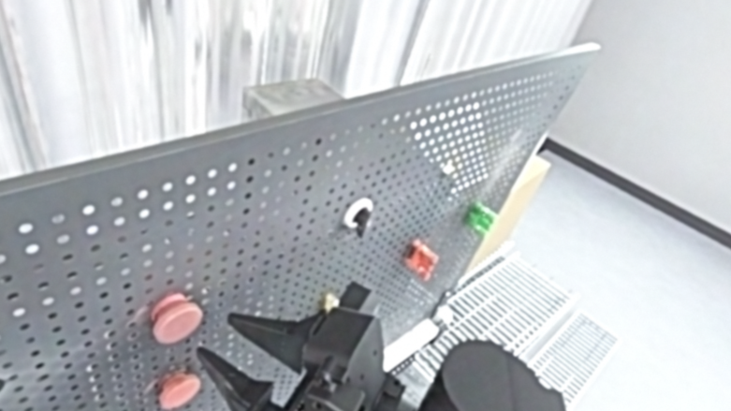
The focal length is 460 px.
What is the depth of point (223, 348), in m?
0.475
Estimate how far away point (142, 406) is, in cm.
44.1
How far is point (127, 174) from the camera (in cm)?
26.6
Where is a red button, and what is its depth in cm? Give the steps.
Pixel: (181, 326)
Edges: (158, 339), (194, 303)
Size in the image = sqrt((194 - 158)^2 + (339 - 303)^2) = 51 px
True size ≈ 3.8 cm
Distance from the camera = focal length * true size / size in the image = 460 * 3.8 / 51 = 34.3 cm
